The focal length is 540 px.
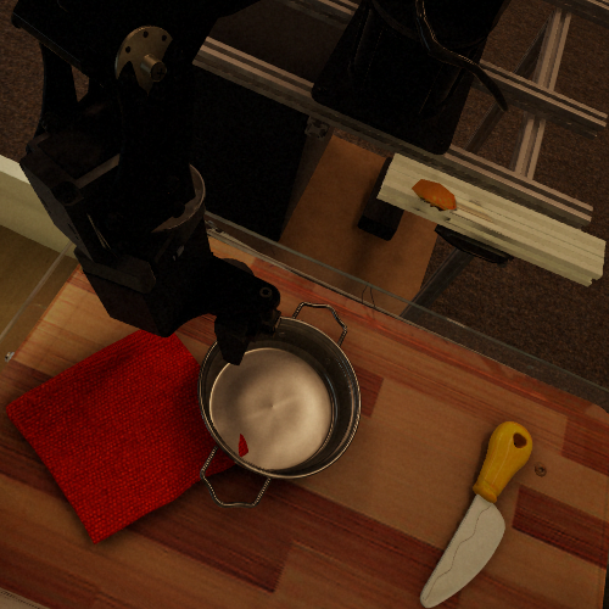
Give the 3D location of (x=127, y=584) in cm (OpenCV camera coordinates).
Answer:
(-9.4, 14.9, 28.1)

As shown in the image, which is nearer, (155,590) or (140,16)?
(140,16)

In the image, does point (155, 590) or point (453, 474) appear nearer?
point (155, 590)

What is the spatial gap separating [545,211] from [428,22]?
0.214m

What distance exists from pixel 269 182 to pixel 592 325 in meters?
0.753

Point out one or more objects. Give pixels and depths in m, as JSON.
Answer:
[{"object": "toy knife", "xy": [476, 536], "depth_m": 0.322}, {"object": "steel pot", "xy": [306, 412], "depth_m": 0.337}]

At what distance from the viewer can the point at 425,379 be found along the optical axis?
36.7cm

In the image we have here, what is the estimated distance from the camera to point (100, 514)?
0.286 meters

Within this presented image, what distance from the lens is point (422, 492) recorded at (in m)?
0.333

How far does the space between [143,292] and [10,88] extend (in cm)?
109.3

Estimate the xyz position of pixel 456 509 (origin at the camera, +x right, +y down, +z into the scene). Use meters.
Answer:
(0.094, 0.128, 0.332)

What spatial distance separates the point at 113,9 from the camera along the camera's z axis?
130 mm

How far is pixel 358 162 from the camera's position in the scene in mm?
918

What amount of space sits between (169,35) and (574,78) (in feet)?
5.122

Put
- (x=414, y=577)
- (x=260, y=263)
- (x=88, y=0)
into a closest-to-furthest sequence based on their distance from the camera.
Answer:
1. (x=88, y=0)
2. (x=414, y=577)
3. (x=260, y=263)

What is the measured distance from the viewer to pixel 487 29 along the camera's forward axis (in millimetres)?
381

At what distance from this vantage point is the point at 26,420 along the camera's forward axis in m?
0.297

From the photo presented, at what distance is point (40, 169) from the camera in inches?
6.36
